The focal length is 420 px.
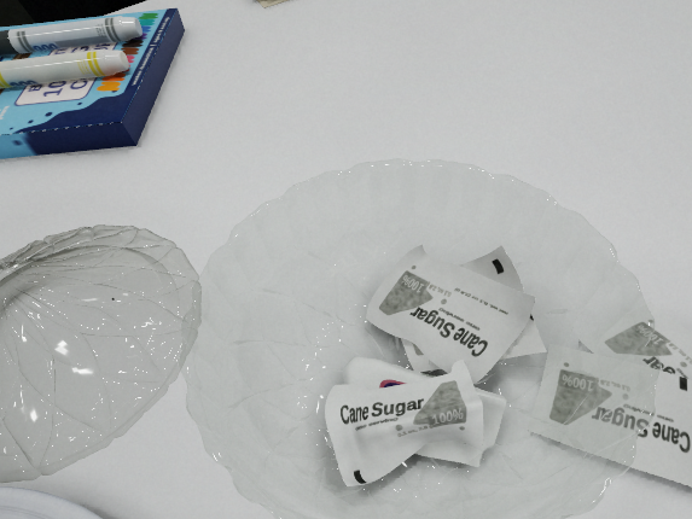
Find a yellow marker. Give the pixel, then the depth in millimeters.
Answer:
[24,73], 295 millimeters

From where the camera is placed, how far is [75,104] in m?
0.28

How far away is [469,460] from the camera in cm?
13.0

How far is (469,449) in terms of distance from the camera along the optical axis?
0.429 feet

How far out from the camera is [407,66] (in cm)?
31.4

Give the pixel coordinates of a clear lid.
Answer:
[56,400]

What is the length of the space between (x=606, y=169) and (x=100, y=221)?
0.27 metres

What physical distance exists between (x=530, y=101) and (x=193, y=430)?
260 millimetres

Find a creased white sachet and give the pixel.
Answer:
(389, 433)

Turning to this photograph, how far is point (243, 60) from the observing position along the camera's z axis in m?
0.34

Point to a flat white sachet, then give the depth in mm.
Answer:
[420, 290], 162 mm

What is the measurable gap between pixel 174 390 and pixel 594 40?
34.4 centimetres

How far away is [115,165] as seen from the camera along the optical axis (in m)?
0.27

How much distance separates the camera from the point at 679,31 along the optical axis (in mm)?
310

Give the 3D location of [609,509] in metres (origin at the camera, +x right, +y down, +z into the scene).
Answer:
(0.083, 0.080, 0.123)

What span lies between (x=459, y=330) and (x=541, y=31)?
274 mm

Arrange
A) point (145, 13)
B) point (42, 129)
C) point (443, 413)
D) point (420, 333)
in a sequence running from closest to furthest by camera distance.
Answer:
point (443, 413), point (420, 333), point (42, 129), point (145, 13)

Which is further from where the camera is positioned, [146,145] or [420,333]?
[146,145]

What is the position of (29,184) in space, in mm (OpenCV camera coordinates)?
(-192, -42, 265)

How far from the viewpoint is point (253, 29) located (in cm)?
37.7

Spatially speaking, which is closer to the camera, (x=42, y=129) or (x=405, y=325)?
(x=405, y=325)
